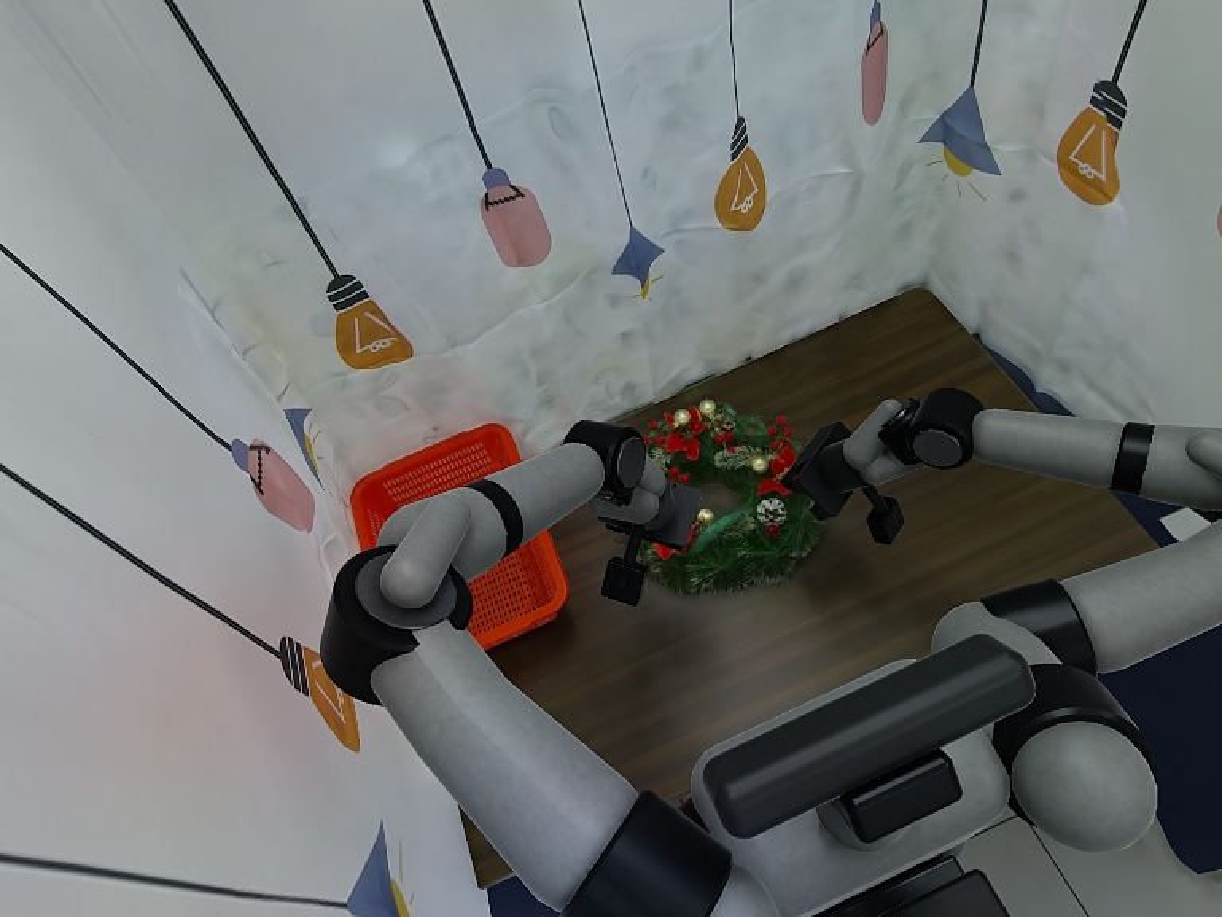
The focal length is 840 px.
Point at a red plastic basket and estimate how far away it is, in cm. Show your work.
Position in the image: (384, 502)
Opposite edges: (354, 520), (508, 430)
Apparent span = sqrt((508 - 354)^2 + (520 - 430)^2) = 178 px
True span: about 26.0 cm
Depth = focal length * true span / apparent span = 840 * 26.0 / 178 = 122.7 cm
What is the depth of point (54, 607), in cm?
47.6
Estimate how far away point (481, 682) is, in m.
0.494
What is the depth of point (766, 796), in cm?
41.6
